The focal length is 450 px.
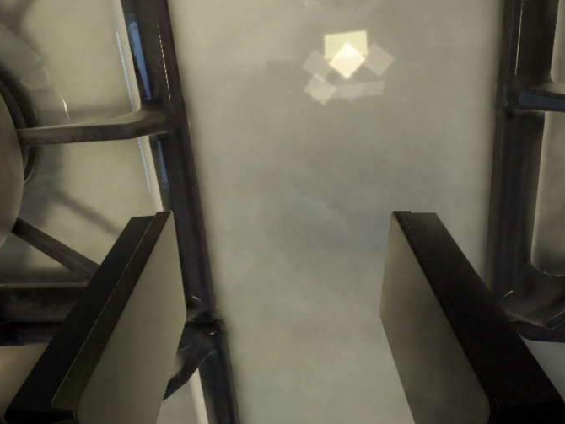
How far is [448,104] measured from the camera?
0.196 m

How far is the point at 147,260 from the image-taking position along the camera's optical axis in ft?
0.189

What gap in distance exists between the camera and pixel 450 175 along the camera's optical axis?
20.8 cm

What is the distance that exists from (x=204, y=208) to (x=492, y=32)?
0.500 ft

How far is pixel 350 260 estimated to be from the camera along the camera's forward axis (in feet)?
0.757

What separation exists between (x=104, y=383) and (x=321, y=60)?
176 millimetres

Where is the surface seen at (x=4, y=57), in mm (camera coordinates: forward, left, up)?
(229, 144, 80)

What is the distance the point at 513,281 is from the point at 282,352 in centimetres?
12.8

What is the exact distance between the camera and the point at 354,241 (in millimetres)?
226

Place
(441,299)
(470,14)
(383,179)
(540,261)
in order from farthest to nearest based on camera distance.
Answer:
1. (540,261)
2. (383,179)
3. (470,14)
4. (441,299)

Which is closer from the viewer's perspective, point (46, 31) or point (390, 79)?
point (390, 79)

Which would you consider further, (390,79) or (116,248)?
(390,79)

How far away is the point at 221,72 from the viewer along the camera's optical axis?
0.202 meters

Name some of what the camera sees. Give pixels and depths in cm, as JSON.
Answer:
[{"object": "burner grate", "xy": [148, 18], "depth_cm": 18.7}]

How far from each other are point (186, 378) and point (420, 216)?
0.199 meters

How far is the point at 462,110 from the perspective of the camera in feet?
0.645

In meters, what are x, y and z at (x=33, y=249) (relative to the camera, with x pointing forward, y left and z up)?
(0.282, 0.157, -0.023)

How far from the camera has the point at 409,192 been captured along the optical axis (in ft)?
0.700
